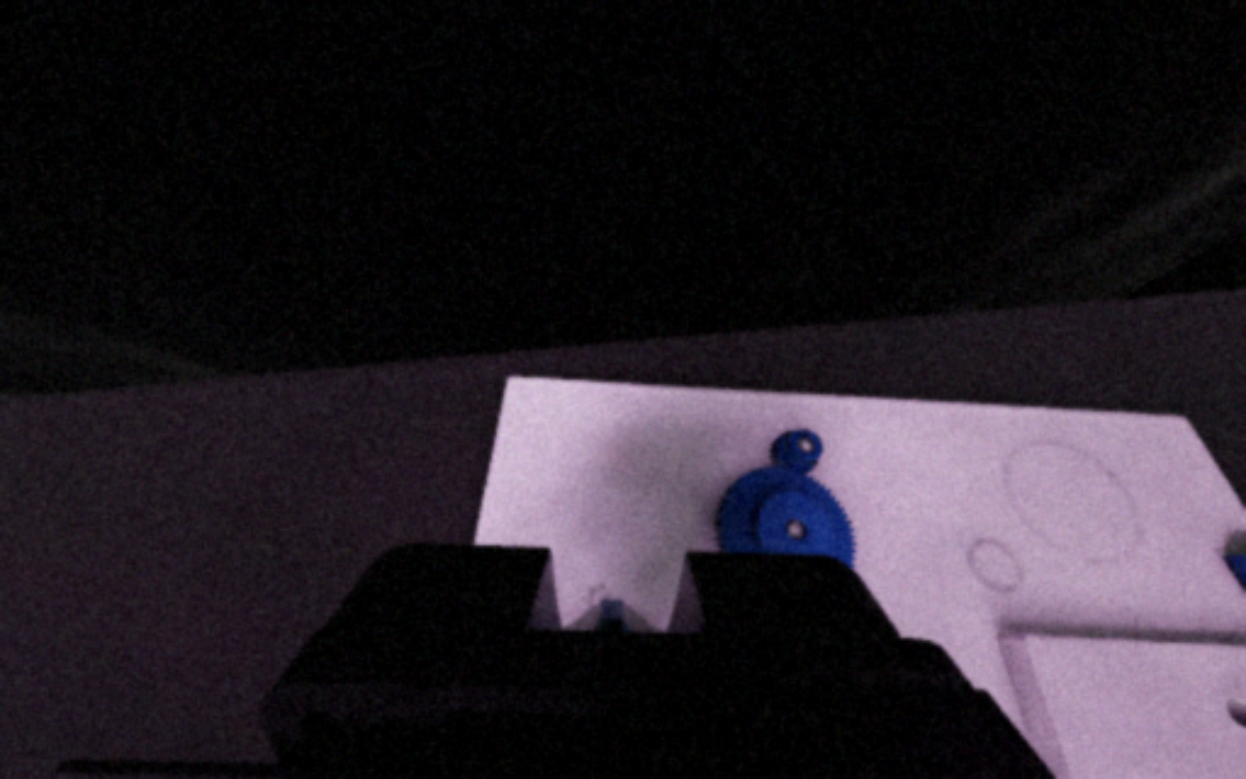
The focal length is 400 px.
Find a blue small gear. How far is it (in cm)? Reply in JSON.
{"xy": [787, 454], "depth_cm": 19.6}
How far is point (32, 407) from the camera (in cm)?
21.5
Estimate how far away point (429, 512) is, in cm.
19.7
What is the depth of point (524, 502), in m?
0.20
